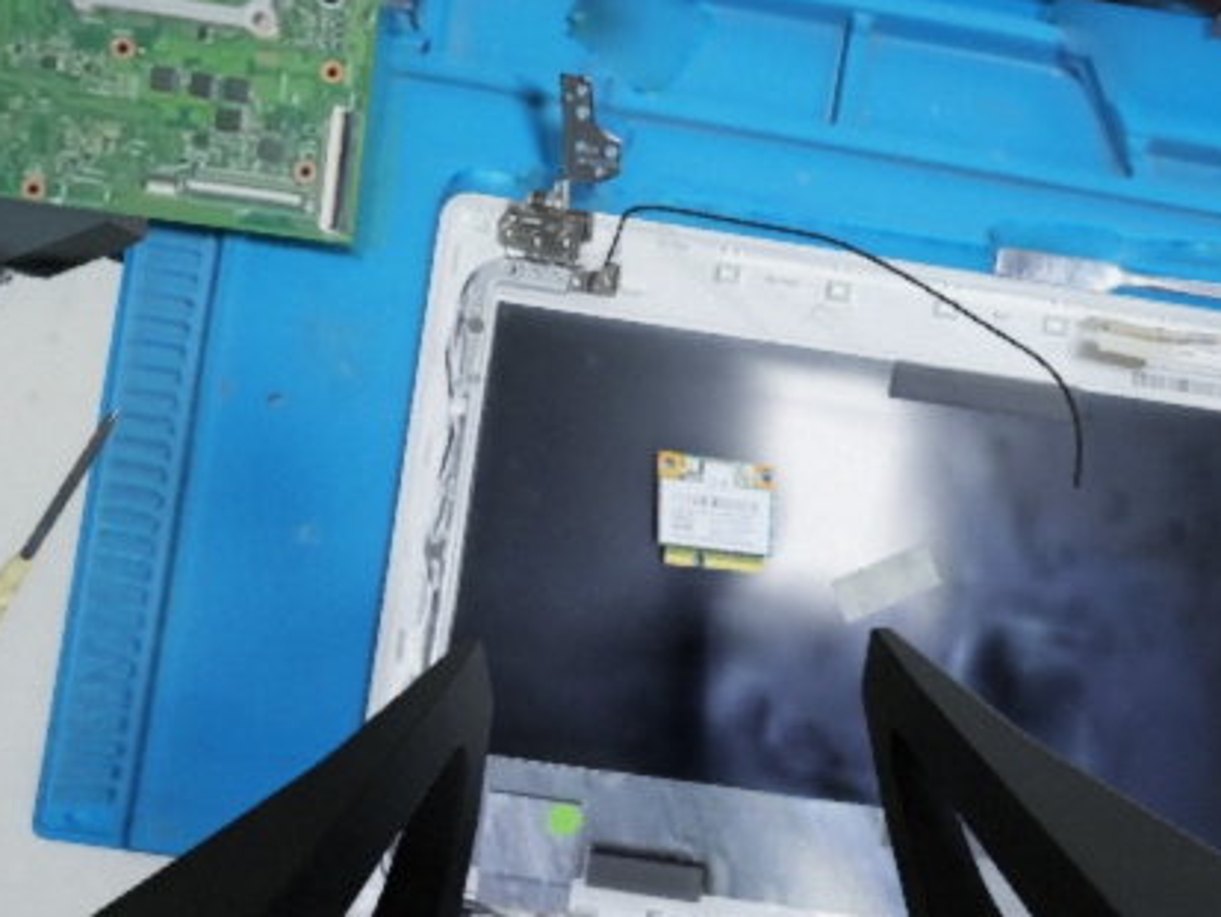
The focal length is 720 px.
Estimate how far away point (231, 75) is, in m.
0.172
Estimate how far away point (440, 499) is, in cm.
19.3
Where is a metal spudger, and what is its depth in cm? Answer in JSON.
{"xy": [1098, 272], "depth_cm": 19.5}
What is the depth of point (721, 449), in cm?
19.3
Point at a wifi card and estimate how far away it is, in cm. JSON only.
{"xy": [706, 523], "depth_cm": 18.7}
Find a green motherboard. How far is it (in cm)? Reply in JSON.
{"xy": [166, 48], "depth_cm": 17.1}
